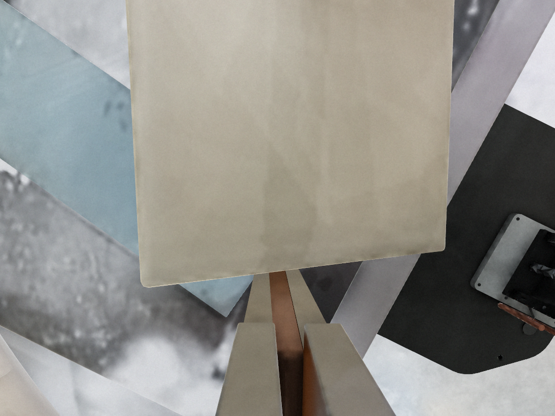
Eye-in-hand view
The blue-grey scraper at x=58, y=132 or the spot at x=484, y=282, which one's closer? the blue-grey scraper at x=58, y=132
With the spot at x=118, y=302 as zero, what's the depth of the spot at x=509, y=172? 485 mm
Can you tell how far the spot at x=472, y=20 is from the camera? 169 mm
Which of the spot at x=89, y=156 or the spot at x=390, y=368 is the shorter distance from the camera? the spot at x=89, y=156
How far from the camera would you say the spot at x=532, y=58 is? 965 mm
